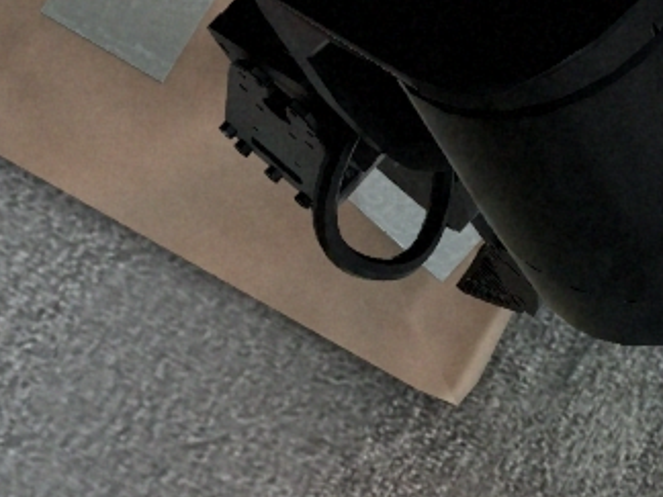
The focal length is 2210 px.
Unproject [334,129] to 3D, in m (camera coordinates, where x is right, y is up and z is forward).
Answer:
(0.001, 0.031, 0.579)

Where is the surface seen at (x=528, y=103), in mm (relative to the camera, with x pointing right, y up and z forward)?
(42, 31, 474)

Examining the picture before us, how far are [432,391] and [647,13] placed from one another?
392 mm

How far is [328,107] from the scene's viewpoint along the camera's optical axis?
574 mm

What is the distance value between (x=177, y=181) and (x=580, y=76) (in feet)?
1.315

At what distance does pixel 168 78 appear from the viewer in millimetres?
861

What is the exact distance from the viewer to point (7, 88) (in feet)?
2.809

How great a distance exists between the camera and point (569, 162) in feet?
1.608

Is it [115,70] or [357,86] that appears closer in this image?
[357,86]

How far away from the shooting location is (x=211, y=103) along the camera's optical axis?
86.0cm

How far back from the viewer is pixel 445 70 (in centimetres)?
48.1

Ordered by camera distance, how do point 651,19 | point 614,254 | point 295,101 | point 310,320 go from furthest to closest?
point 310,320
point 295,101
point 614,254
point 651,19

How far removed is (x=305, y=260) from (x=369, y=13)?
1.171ft

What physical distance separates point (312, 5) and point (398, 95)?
62mm

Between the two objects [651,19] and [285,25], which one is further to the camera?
[285,25]

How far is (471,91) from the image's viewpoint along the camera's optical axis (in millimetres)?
475

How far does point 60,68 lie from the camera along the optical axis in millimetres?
859
